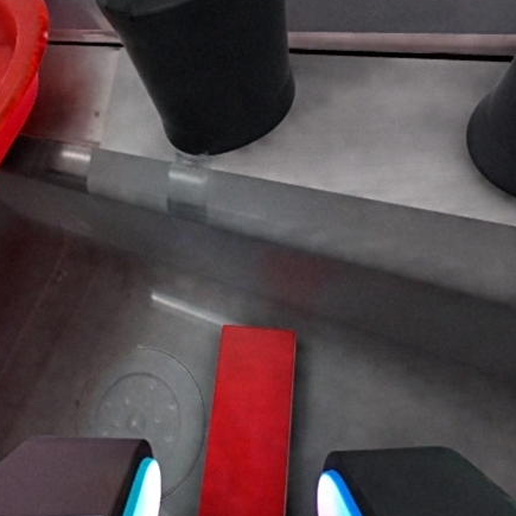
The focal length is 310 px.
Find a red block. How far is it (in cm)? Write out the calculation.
Pixel: (250, 355)
Edges: (204, 471), (286, 481)
Span in pixels = √((286 - 204)² + (481 - 471)²) = 83 px
True span ≈ 2.9 cm
Depth = focal length · true span / span in pixels = 310 · 2.9 / 83 = 10.8 cm
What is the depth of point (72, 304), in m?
0.167
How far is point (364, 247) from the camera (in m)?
0.071
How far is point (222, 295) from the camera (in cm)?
13.7
